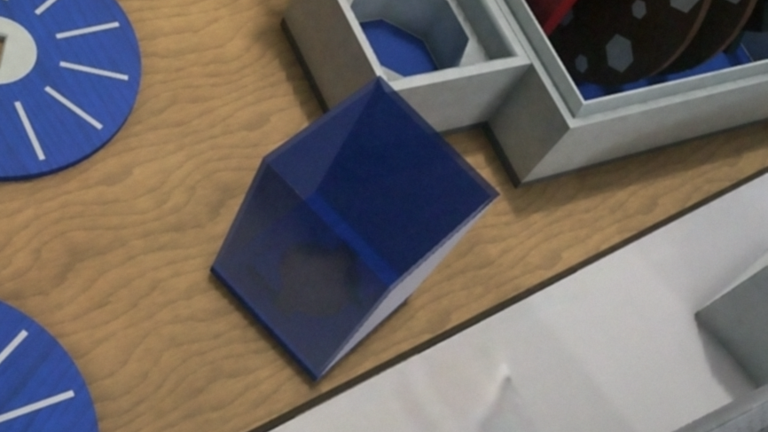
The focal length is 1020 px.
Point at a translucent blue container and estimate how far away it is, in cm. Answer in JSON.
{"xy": [335, 250], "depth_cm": 30.8}
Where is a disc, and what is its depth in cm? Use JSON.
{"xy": [35, 122], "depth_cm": 37.7}
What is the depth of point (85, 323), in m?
0.35
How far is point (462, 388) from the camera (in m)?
0.39
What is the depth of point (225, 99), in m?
0.41
